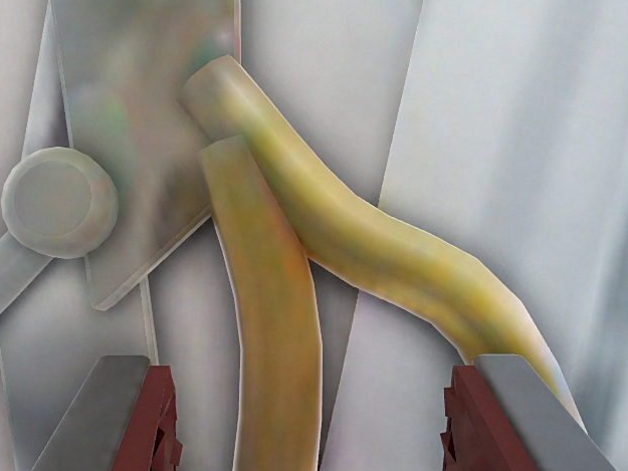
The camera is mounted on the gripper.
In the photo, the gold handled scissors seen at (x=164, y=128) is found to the left of the gripper.
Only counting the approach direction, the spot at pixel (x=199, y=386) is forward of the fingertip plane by 24 millimetres.
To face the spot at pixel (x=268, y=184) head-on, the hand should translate 5 millimetres to the left and 21 millimetres up.
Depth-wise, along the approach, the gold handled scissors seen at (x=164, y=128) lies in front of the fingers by 31 millimetres.
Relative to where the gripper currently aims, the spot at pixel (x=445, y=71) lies 21 millimetres to the right and 35 millimetres up.
